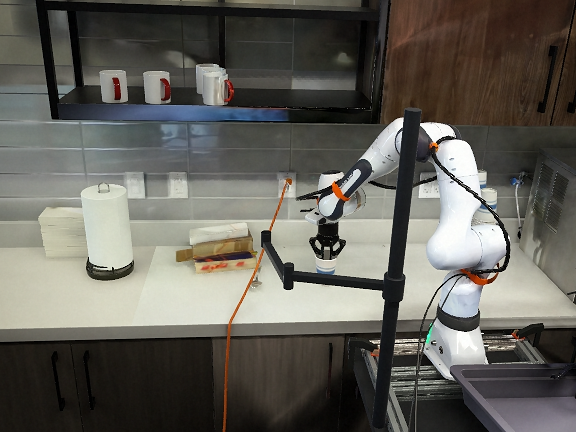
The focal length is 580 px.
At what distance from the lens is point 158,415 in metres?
2.04

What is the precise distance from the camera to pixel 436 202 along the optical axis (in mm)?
2450

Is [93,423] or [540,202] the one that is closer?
[93,423]

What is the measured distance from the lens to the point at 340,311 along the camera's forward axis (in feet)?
6.50

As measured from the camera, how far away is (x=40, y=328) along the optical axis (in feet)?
6.09

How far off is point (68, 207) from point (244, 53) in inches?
36.07

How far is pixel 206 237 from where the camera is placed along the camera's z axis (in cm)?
224.9

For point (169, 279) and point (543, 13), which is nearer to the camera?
point (543, 13)

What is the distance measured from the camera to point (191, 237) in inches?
87.61

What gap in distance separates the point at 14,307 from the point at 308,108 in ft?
3.90

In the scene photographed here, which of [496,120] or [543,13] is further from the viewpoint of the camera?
[496,120]

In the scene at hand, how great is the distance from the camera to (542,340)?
2.03m

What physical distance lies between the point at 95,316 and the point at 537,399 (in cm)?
136.9

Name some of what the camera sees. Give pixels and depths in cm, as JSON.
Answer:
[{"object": "paper towel roll", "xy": [112, 204], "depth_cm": 204.2}, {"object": "white box", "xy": [205, 235], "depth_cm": 224.5}]

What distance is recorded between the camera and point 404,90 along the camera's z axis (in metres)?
1.90

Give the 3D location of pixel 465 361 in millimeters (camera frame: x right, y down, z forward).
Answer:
(489, 401, 1581)

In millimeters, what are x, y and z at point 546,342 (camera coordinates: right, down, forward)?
(920, 450, 2035)

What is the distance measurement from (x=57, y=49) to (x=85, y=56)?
98 mm
